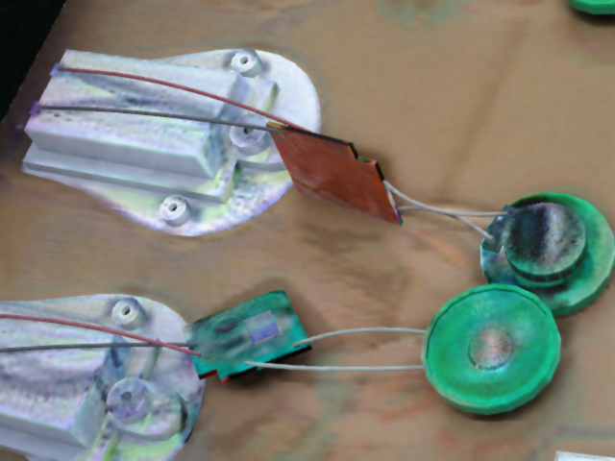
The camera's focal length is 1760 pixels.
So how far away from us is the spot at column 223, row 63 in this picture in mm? I'd estimate 451 mm.
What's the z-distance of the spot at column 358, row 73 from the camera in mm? 433 mm or so.
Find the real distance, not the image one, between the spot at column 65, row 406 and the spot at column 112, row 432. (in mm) Straight line: 12 mm.
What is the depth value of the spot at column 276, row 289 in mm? Maybe 407 mm.
